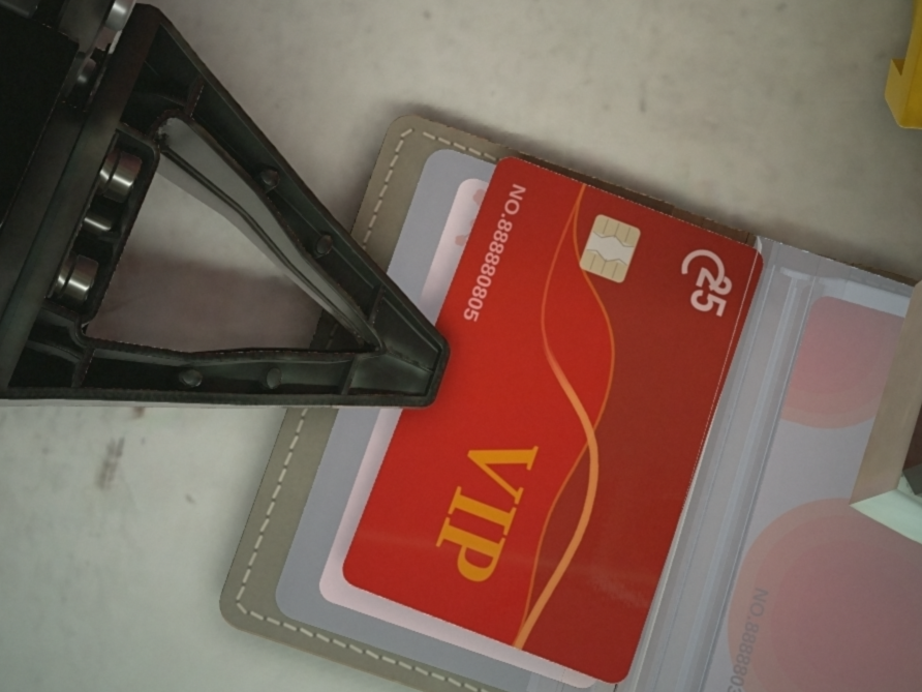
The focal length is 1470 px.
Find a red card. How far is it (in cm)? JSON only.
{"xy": [634, 359], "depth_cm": 27.2}
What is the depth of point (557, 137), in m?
0.302
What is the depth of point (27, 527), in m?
0.286
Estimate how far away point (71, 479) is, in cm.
28.8
